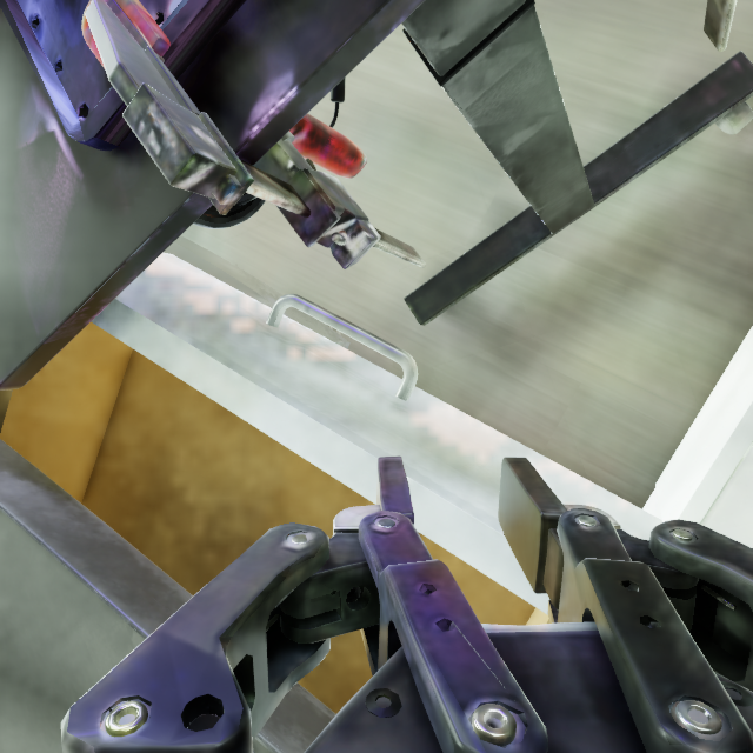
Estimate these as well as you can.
[request] Tell me whether the point at <414, 505> is above or below the gripper axis in the wrist view, and how far. In centimeters, please. Answer in JSON. Use signs: + is up.
[reply] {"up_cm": -4.0}
[request] how far is the point at <90, 439> in front of gripper along the direction its pointing
In centimeters, please. Answer in JSON.
[reply] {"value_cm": 30.0}
[request] What's the camera's distance to the point at <414, 505>, in centimeters? Answer in JSON.
[reply] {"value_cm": 24.4}
[request] Vertical offset of the point at <42, 524> w.r.t. gripper axis, end-effector frame. In centimeters, please. Answer in JSON. Use signs: + is up.
[reply] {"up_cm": -7.0}
